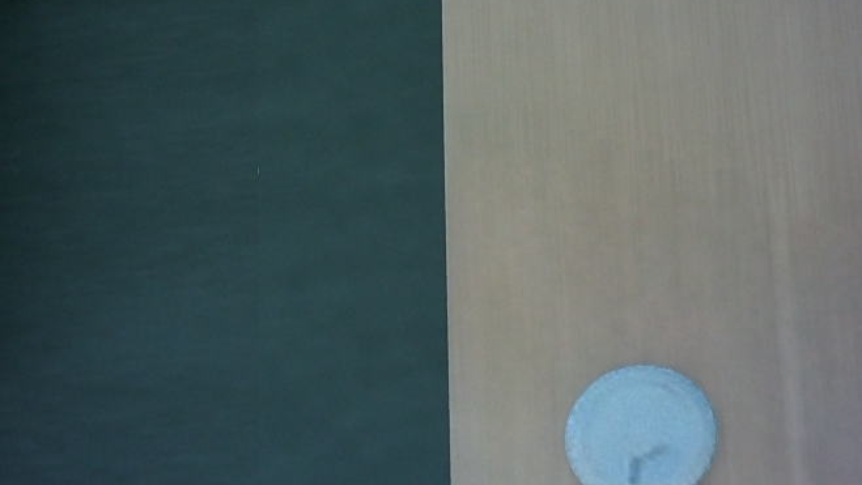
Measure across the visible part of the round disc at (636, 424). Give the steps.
Physical span ≈ 7.8 cm
Edge pixels: (566, 424), (718, 424)
Span in pixels = 718 - 566 = 152 px
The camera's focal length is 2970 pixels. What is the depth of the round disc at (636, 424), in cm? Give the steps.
Depth = focal length · physical span / span in pixels = 2970 · 7.8 / 152 = 152.4 cm
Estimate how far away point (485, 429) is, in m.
1.53
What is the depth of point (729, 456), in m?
1.51
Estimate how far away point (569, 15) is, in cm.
163.4
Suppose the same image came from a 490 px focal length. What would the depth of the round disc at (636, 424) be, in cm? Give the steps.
Depth = focal length · physical span / span in pixels = 490 · 7.8 / 152 = 25.1 cm
